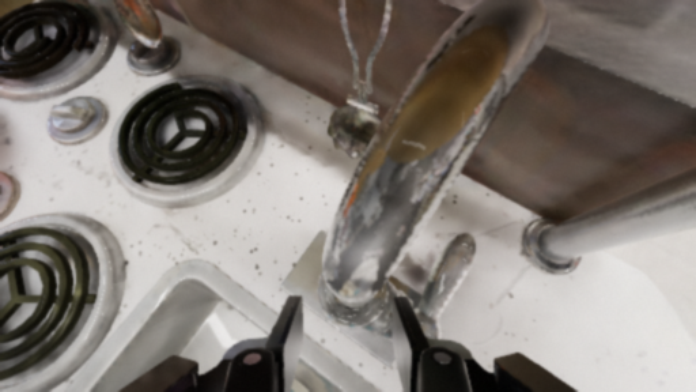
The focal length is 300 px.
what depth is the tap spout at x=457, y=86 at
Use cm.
roughly 4.8 cm
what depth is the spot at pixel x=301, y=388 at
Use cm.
roughly 23.6 cm
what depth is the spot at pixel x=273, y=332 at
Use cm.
roughly 9.6 cm
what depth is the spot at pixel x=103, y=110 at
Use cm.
roughly 27.8 cm
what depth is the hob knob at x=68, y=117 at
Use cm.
roughly 26.6 cm
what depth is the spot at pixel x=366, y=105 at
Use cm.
roughly 15.9 cm
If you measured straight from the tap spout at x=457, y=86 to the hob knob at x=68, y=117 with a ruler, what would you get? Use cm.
roughly 35.0 cm
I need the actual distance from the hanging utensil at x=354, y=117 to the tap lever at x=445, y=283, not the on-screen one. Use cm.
roughly 11.2 cm
